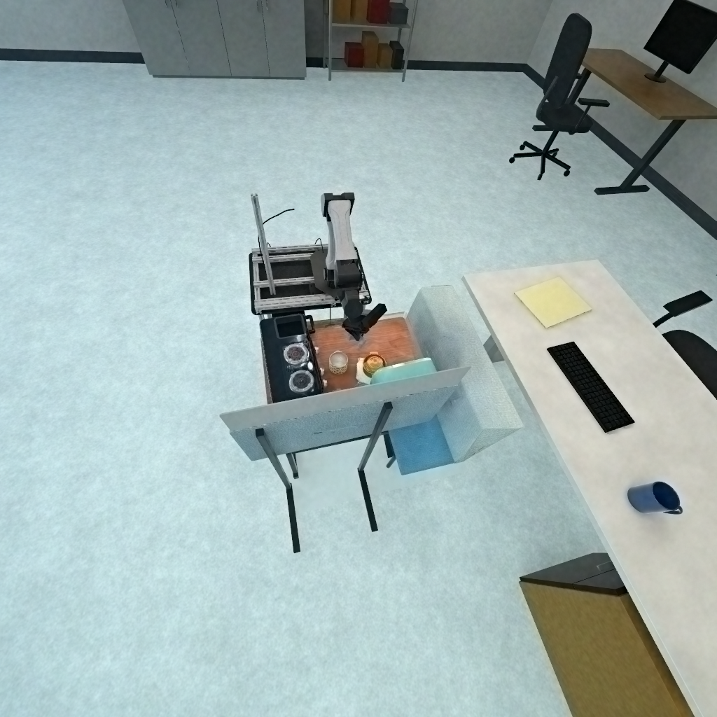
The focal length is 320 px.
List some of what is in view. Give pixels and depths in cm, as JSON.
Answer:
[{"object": "blue mug", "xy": [650, 496], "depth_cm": 94.6}, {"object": "black keyboard", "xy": [565, 353], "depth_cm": 127.4}, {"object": "dark blue toy stove", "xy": [277, 339], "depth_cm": 119.3}]

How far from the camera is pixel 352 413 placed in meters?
0.962

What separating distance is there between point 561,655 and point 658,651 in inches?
19.40

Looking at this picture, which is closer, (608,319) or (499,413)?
(499,413)

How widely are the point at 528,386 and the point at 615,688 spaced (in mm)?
1005

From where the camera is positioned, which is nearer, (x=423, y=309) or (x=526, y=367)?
(x=526, y=367)

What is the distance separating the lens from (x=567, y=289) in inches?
58.29

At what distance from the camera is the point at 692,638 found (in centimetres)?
84.8

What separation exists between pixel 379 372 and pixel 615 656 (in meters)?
1.180

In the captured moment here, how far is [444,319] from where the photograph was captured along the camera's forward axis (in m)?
1.267

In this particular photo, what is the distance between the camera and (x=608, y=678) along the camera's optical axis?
1071mm

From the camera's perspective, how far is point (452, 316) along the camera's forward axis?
125.5cm

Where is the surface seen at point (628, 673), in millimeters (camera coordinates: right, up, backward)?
(833, -973, -995)

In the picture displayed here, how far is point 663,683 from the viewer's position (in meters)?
0.890

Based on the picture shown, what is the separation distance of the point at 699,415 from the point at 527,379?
2.128 feet

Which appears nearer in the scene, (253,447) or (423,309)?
(253,447)

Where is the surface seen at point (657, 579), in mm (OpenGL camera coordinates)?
(844, -625, -911)

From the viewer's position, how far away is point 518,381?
4.019ft
